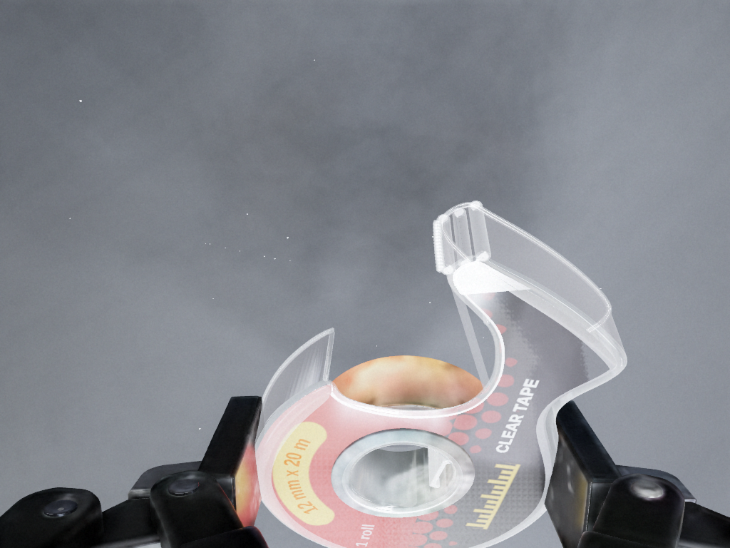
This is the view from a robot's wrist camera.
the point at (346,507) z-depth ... 6.6 inches.
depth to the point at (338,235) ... 7.7 inches.
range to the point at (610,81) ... 6.9 inches.
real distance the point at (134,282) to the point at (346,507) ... 3.2 inches.
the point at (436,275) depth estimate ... 8.1 inches.
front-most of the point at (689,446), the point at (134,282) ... The point at (134,282).
